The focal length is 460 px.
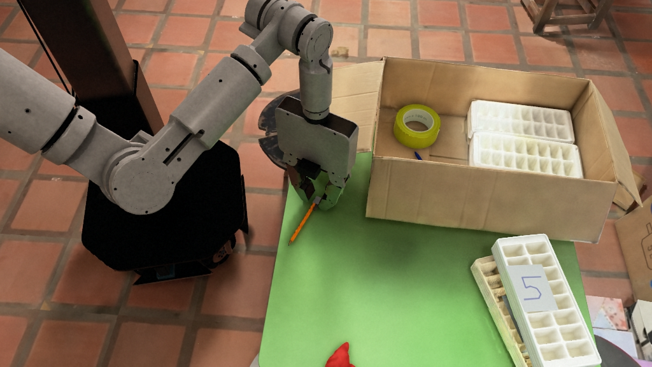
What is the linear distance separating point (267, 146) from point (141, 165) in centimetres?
60.2

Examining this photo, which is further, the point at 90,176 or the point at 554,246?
the point at 554,246

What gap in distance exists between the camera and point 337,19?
8.345 feet

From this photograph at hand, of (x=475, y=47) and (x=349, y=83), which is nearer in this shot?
(x=349, y=83)

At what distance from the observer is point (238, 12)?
2563mm

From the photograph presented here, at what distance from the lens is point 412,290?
955 mm

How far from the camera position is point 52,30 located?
3.071 ft

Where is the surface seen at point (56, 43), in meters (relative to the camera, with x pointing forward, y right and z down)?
(0.963, -0.562, -0.292)

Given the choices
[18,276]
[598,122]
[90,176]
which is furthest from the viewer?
[18,276]

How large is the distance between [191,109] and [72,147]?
158mm

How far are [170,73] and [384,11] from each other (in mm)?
1215

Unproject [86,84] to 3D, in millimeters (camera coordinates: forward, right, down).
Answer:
(1061, -552, -228)

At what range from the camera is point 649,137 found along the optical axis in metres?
2.105

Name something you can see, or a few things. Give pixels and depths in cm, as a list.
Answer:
- yellow tape roll (424, 142): 113.4 cm
- open cardboard box (401, 181): 94.8 cm

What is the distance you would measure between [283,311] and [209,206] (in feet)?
2.357

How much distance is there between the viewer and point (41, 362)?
1518 mm

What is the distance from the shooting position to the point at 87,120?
612mm

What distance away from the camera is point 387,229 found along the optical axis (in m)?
1.034
